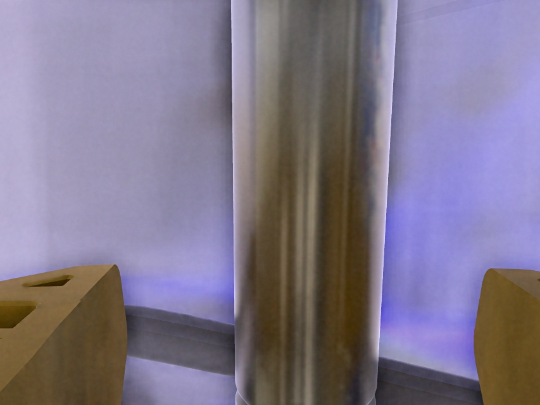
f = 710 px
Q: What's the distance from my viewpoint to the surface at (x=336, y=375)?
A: I'd estimate 9.4 cm.
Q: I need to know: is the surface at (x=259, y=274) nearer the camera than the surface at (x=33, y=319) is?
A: No
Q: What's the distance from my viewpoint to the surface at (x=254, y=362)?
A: I'd estimate 9.7 cm.
